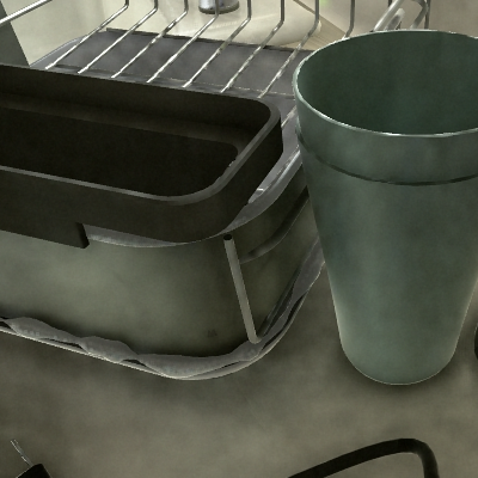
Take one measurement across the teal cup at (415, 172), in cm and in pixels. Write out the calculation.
Physical size: about 15.6 cm
Endpoints: (415, 30), (415, 382)
Size in pixels = 382 - 30 = 352 px
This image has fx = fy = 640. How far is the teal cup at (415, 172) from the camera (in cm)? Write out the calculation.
Distance from the camera = focal length * physical size / size in pixels = 640 * 15.6 / 352 = 28.4 cm
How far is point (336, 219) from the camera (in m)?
0.24
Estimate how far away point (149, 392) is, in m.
0.31
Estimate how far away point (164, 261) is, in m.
0.23
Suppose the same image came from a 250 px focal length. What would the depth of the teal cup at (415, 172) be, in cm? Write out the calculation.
Distance from the camera = focal length * physical size / size in pixels = 250 * 15.6 / 352 = 11.1 cm
